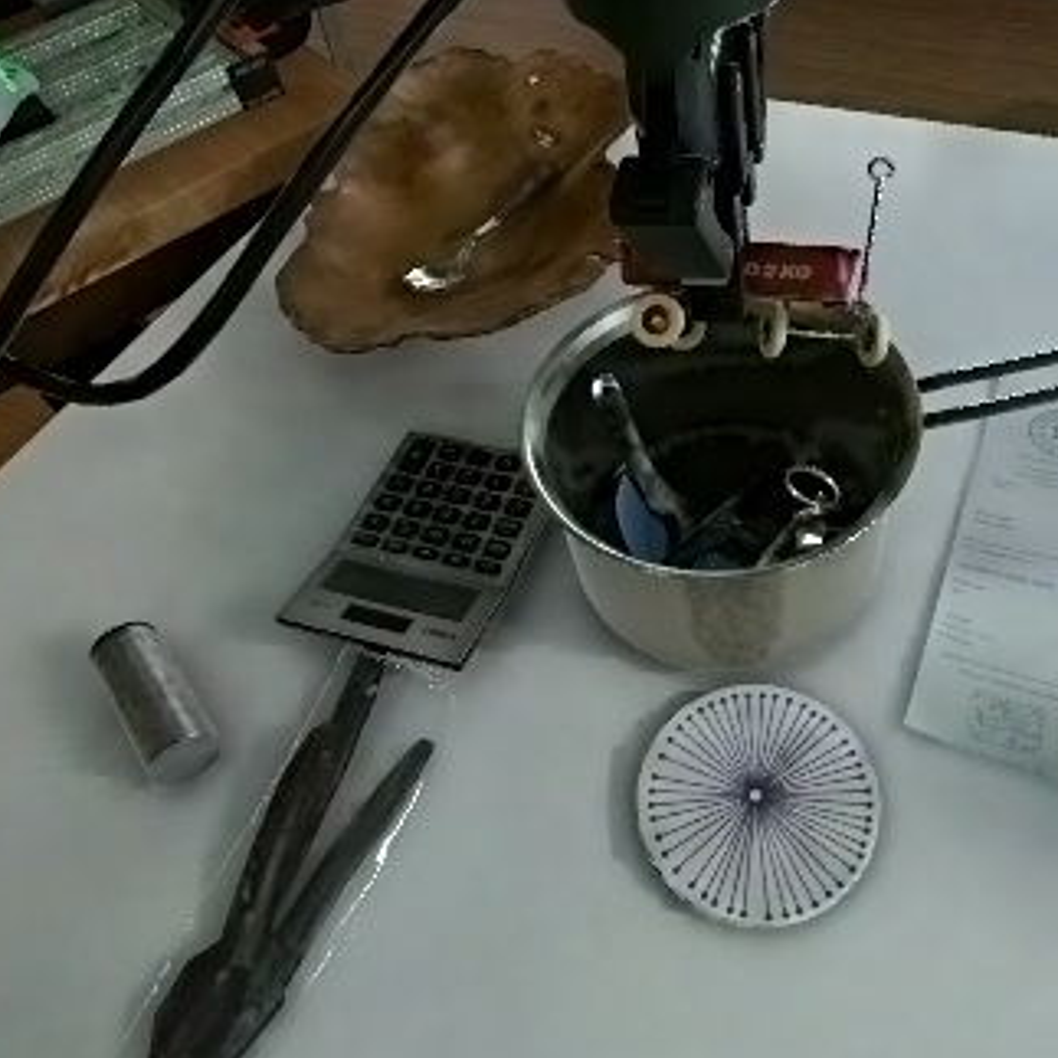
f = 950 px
Q: Estimate how far the grey calculator @ (437, 597) lies from the till receipt @ (1023, 673) in the physical scene. (Unit: metres)
A: 0.279 m
Q: What's the white round disc's width (metres)?
A: 0.103 m
Q: Between the red wagon @ (794, 263) and the white round disc @ (787, 813), what's the distance (metres)?
A: 0.226 m
Q: Looking at this photo, what's the depth of the silver cylinder (metres)?
A: 0.427 m
Q: If you measured from the camera, would the red wagon @ (794, 263) or the till receipt be closer?
A: the red wagon
Q: what depth is the white round disc at
(Unit: metres)
A: 0.399 m
